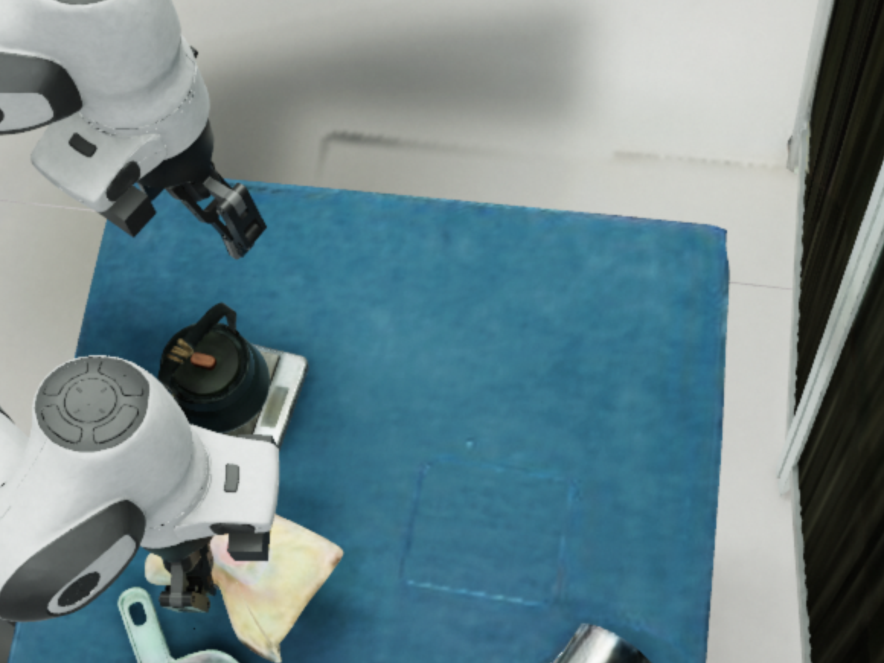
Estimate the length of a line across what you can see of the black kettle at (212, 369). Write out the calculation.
Physical size ~ 9.9 cm
Edges: (183, 327), (249, 421)
Apparent size = sqrt((249 - 183)**2 + (421 - 327)**2) = 115 px
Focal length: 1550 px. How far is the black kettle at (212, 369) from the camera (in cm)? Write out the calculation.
Depth = focal length * physical size / apparent size = 1550 * 9.9 / 115 = 133.4 cm
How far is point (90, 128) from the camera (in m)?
1.07
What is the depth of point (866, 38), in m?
1.62
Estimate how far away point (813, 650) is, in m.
1.92
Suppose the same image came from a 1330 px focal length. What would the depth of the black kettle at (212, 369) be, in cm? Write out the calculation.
Depth = focal length * physical size / apparent size = 1330 * 9.9 / 115 = 114.5 cm
